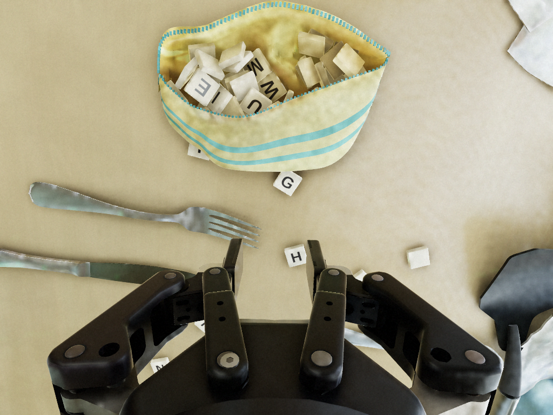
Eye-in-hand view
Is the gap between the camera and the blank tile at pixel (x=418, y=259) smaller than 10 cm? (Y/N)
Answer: N
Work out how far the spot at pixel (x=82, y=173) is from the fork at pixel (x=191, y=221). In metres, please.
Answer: About 0.103 m.
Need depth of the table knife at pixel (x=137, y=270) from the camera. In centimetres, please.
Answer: It's roughly 30.8 cm from the lens.
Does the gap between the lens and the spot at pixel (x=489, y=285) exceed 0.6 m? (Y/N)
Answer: N
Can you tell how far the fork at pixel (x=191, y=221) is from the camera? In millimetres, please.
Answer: It's roughly 289 mm from the lens.
